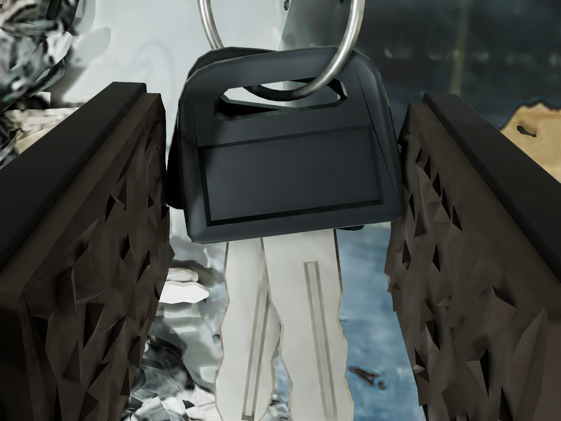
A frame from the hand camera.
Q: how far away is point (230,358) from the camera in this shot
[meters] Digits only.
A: 0.09
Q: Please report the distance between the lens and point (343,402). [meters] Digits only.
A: 0.08
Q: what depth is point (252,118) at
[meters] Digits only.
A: 0.07
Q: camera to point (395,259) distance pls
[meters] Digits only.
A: 0.08
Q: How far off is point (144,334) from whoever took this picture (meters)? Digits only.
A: 0.07
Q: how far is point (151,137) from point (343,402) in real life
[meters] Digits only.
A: 0.04
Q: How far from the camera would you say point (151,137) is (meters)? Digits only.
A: 0.07
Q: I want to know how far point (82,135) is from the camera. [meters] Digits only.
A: 0.06
